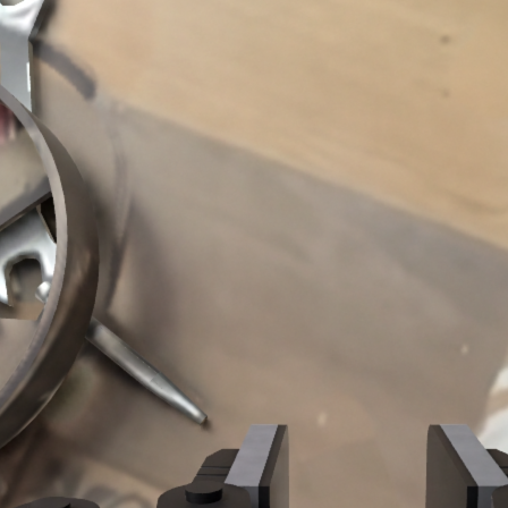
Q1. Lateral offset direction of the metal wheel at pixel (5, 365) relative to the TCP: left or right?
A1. Left, no doubt.

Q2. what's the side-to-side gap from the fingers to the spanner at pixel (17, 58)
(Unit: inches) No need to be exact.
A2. I'd say 5 inches left.

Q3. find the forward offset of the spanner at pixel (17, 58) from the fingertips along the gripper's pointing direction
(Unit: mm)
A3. About 167 millimeters.

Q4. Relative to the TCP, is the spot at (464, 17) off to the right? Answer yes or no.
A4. Yes.

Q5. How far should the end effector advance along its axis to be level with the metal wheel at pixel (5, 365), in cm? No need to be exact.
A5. About 12 centimeters.

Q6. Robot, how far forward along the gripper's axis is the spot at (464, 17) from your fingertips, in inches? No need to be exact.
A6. Still 6 inches.

